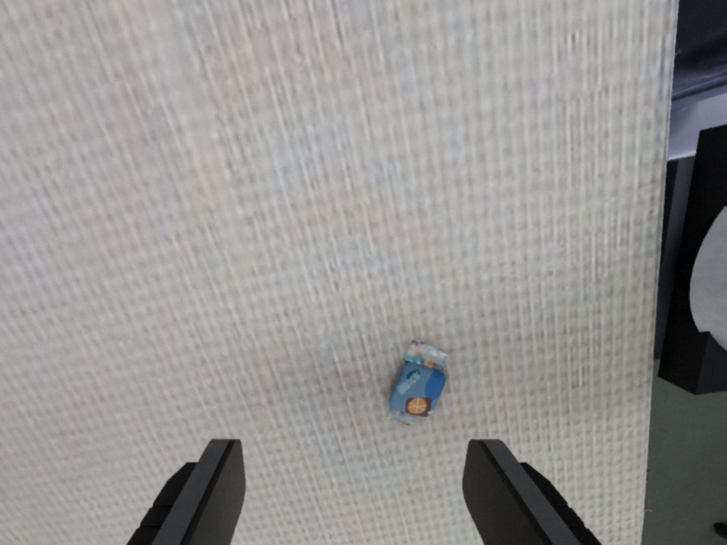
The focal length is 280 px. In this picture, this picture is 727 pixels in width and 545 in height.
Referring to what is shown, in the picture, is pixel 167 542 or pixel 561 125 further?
pixel 561 125

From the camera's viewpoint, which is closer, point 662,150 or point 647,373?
point 662,150

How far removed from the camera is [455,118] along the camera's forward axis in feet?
0.591

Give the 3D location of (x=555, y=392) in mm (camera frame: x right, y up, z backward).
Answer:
(145, -96, -226)

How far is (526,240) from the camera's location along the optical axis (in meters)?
0.200

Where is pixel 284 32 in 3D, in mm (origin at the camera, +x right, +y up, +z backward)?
(-46, 130, -161)

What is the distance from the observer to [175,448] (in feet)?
0.659

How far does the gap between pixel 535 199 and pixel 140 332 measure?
0.284m

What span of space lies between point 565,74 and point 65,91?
0.287 meters

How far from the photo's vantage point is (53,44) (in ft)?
0.481

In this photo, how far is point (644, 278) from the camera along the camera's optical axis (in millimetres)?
214

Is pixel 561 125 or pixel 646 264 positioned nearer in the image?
pixel 561 125

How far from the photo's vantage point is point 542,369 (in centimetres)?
22.1

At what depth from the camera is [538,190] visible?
0.194 metres

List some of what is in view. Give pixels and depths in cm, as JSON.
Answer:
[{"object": "small blue packet", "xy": [412, 389], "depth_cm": 20.2}]

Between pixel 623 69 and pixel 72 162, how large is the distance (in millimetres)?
328

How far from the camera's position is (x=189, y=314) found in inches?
7.17

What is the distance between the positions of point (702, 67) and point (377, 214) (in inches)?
14.30
